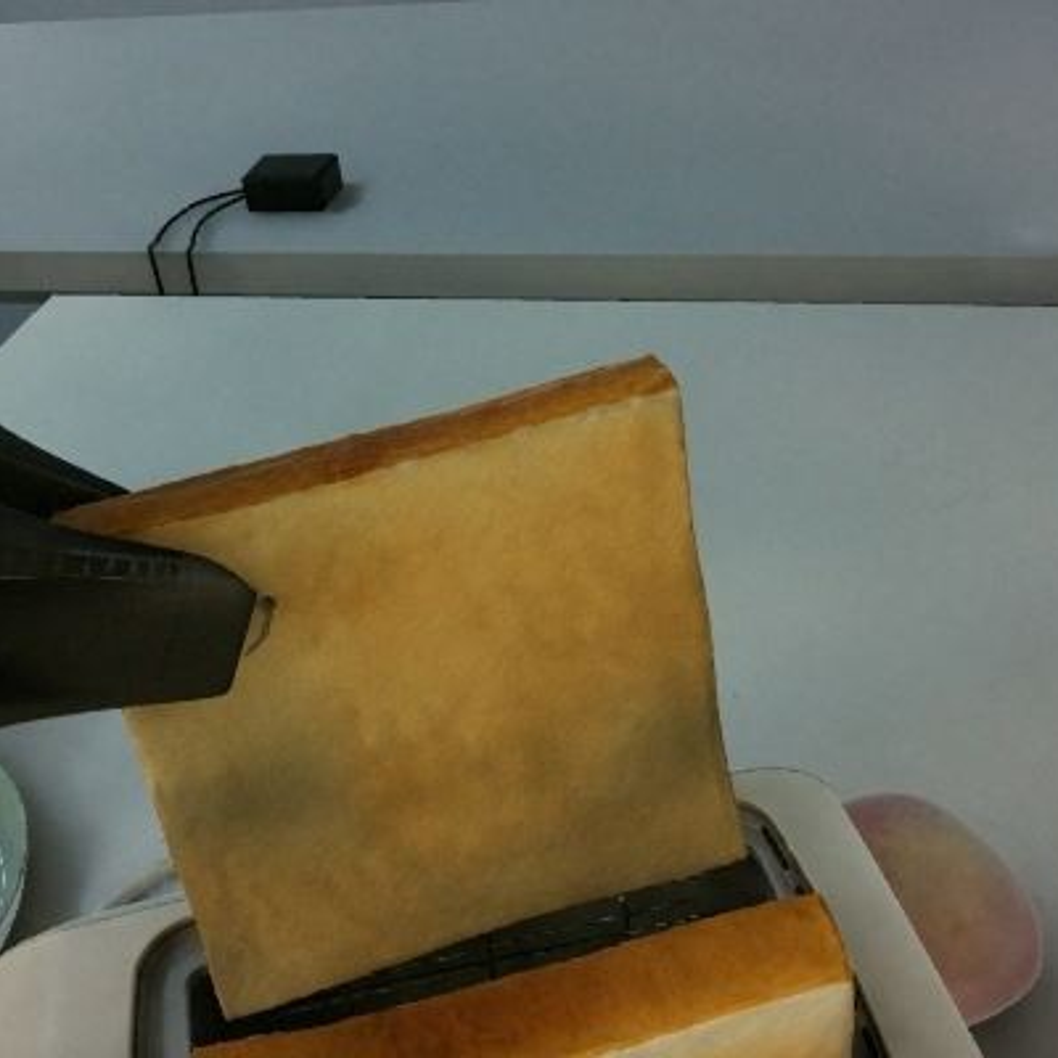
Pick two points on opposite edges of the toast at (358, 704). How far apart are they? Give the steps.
Actual size ≈ 10.9 cm
Opposite edges: (143, 766), (706, 605)
Apparent size = sqrt((706 - 143)^2 + (766 - 605)^2) = 586 px
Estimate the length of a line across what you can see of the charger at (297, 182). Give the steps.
Actual size ≈ 7.2 cm
Opposite edges: (241, 182), (343, 182)
Apparent size = 343 - 241 = 102 px
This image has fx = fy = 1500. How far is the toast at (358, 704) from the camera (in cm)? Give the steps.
Depth = focal length * actual size / apparent size = 1500 * 10.9 / 586 = 27.9 cm
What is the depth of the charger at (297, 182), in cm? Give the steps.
Depth = focal length * actual size / apparent size = 1500 * 7.2 / 102 = 105.9 cm
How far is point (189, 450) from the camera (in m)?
0.848
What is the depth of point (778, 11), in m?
1.298
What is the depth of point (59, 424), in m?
0.892
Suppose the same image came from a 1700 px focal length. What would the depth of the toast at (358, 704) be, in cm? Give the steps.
Depth = focal length * actual size / apparent size = 1700 * 10.9 / 586 = 31.6 cm
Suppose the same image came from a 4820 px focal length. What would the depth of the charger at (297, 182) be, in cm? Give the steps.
Depth = focal length * actual size / apparent size = 4820 * 7.2 / 102 = 340.2 cm
